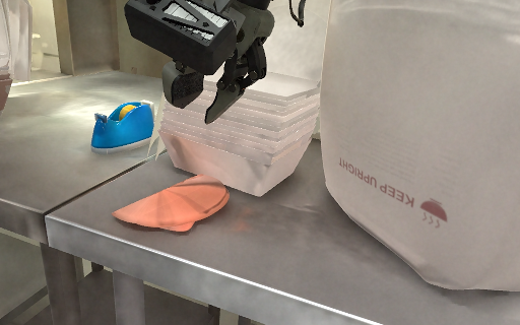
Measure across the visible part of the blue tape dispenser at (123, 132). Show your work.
Actual size ≈ 7.7 cm
Edges: (119, 105), (126, 151)
Size in the image = sqrt((126 - 119)^2 + (151 - 105)^2) = 47 px
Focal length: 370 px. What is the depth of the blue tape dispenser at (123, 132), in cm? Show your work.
Distance = focal length * actual size / size in the image = 370 * 7.7 / 47 = 60.6 cm
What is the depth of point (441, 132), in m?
0.309
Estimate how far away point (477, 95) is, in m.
0.281
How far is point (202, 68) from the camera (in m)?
0.236
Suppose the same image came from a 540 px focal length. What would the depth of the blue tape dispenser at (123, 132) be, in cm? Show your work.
Distance = focal length * actual size / size in the image = 540 * 7.7 / 47 = 88.5 cm
